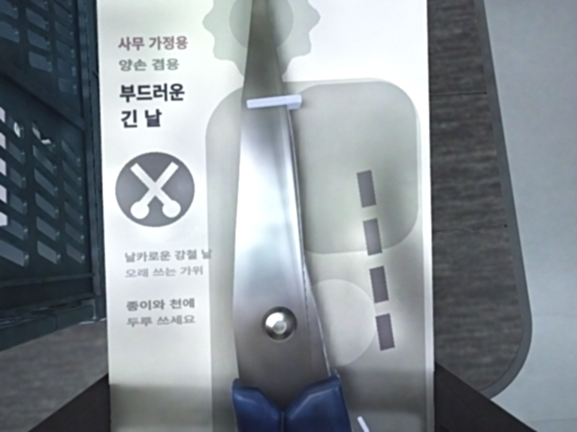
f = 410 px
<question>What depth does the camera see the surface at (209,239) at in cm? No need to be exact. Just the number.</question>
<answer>9</answer>
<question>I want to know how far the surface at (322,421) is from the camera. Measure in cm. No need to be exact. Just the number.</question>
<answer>9</answer>
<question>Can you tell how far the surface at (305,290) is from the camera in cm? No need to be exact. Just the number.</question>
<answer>9</answer>
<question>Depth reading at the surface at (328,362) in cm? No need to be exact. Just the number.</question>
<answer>10</answer>
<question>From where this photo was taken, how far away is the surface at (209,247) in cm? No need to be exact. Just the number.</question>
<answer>9</answer>
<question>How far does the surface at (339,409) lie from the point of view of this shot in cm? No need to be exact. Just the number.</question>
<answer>9</answer>
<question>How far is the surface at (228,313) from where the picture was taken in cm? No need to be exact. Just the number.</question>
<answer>9</answer>
